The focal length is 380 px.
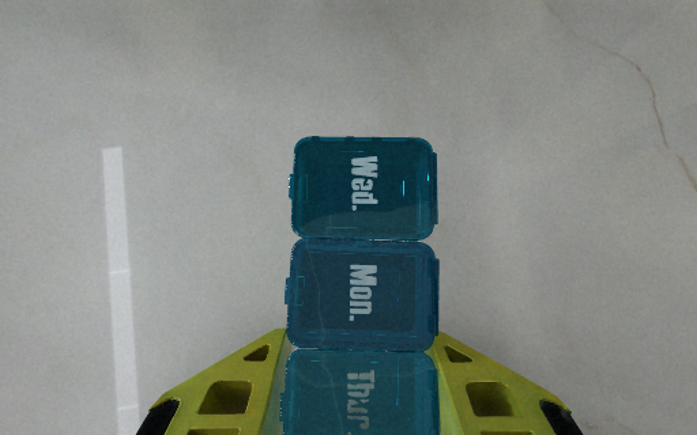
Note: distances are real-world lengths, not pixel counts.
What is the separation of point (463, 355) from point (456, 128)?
0.103 m

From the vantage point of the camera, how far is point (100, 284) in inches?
5.96

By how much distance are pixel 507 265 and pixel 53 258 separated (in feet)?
0.605

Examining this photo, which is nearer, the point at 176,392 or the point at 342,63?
the point at 176,392

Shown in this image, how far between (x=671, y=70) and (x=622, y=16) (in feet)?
0.110

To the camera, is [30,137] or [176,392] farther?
[30,137]

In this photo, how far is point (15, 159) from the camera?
6.21 inches

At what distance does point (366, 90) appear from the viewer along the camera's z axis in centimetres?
16.9

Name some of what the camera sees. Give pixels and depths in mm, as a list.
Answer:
- teal pill organizer [365,369]: 98 mm

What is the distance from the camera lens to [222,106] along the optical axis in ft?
0.542

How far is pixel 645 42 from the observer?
179mm

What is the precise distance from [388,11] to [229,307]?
149mm

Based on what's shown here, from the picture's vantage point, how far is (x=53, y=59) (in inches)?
6.51

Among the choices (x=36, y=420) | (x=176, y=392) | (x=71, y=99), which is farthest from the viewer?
(x=71, y=99)

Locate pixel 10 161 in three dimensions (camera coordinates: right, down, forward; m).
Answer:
(-0.140, -0.023, 0.158)

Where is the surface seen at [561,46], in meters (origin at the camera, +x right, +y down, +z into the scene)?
(0.099, -0.079, 0.177)

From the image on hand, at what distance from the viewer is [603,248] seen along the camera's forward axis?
16.3 cm

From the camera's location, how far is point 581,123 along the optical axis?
0.562ft
